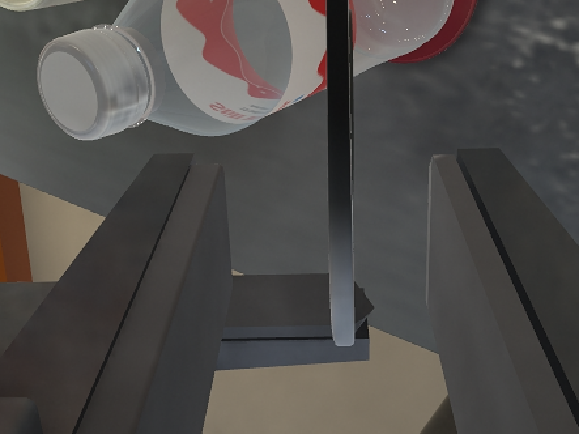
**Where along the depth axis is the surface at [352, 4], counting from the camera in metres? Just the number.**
0.286

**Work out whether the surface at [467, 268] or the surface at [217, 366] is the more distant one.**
surface at [217, 366]

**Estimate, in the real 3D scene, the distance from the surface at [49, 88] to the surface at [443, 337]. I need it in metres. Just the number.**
0.186

